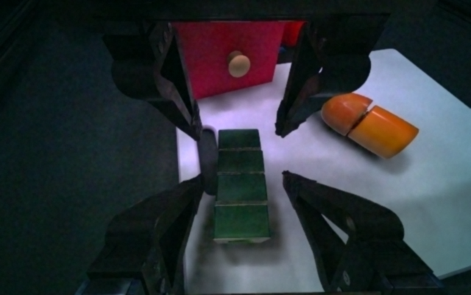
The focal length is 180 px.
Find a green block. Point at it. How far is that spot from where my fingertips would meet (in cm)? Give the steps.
Where the fingertips would meet: at (243, 176), depth ≈ 15.1 cm
Green block: at (226, 164), depth ≈ 14.1 cm
Ahead = object depth − fingertip depth = 14.1 − 15.1 = -1.0 cm
Right of the fingertips ≈ -1.4 cm
Down from the fingertips ≈ -1.0 cm
Total distance = √(ahead² + right² + down²) = √((-1.0)² + (-1.4)² + (-1.0)²) = 2.0 cm
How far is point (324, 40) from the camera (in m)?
0.08
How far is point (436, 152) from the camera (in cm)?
19.0
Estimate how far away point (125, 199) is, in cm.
16.9
